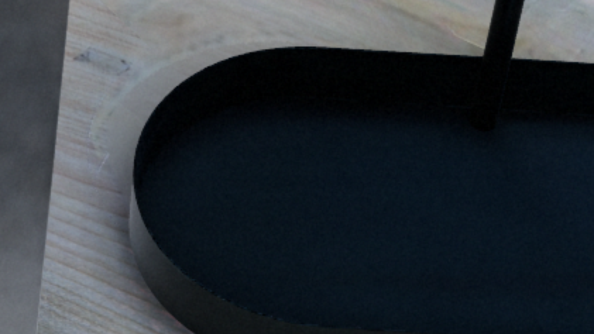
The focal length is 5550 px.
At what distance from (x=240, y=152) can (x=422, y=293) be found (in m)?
0.103

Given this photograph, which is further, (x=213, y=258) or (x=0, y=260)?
(x=213, y=258)

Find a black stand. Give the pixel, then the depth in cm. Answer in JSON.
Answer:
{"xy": [538, 167], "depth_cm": 229.4}

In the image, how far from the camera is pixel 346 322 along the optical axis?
7.302 ft

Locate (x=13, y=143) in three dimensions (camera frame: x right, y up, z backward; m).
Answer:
(-0.088, 0.007, -1.716)

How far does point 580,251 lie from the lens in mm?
2264

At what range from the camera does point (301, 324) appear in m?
2.184

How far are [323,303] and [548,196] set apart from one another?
4.51 inches

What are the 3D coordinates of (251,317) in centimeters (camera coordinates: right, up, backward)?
(-1.8, -6.0, -218.9)

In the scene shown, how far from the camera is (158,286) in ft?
7.282

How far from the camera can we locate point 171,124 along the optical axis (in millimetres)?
2277

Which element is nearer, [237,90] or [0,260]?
[0,260]

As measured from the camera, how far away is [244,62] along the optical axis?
2284 millimetres

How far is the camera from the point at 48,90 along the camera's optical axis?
1730 millimetres

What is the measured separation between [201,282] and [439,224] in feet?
0.345

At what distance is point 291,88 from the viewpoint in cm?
230.3

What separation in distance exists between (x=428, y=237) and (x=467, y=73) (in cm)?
7.9
